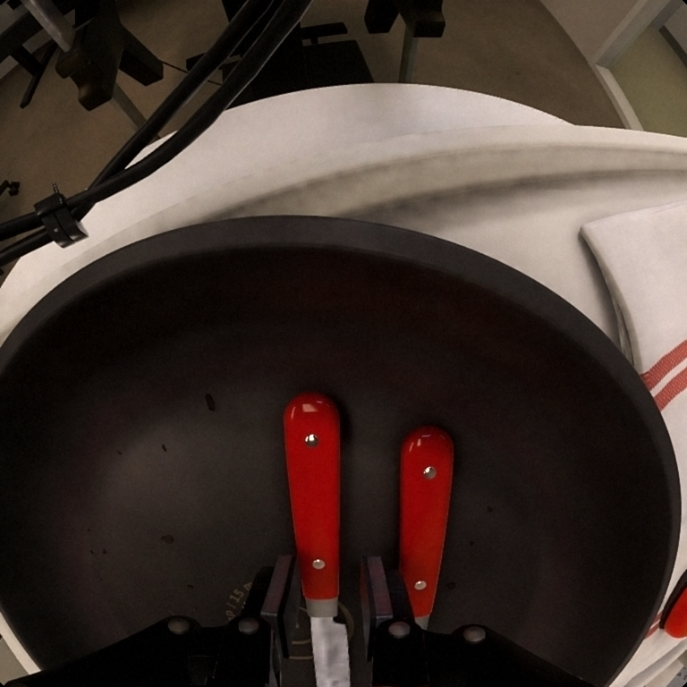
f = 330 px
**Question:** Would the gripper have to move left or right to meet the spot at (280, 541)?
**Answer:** left

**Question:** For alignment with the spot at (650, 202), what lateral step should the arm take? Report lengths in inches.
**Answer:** right by 7.5 inches

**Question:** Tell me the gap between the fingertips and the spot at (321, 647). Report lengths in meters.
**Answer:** 0.053 meters

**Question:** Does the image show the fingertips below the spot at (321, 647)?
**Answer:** no

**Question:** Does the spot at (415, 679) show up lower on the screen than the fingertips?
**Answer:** yes

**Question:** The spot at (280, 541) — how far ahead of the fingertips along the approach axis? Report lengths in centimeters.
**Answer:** 1.1 centimeters

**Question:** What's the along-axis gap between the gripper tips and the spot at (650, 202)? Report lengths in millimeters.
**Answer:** 14 millimeters

